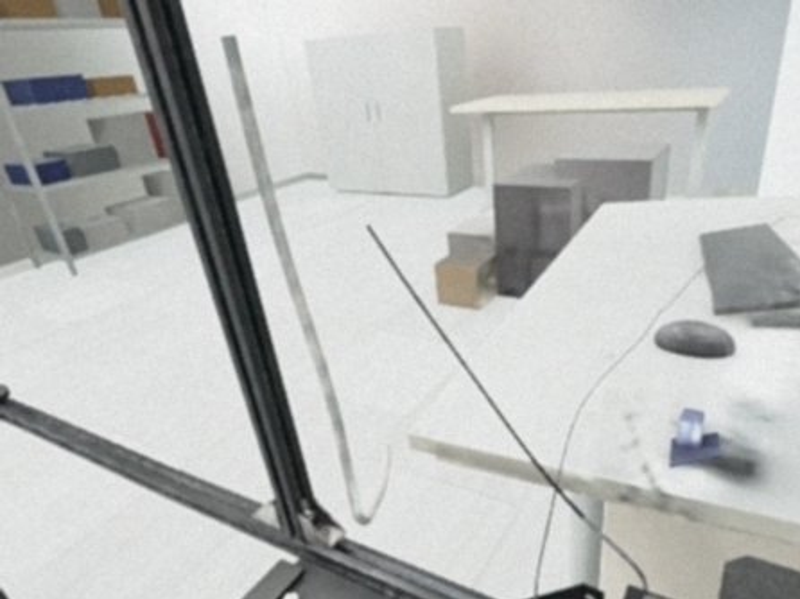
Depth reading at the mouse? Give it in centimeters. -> The mouse sits about 71.2 cm away.
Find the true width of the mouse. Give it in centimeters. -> The mouse: about 5.0 cm.
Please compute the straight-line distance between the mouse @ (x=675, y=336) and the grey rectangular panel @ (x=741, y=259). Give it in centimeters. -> Around 34.5 cm.
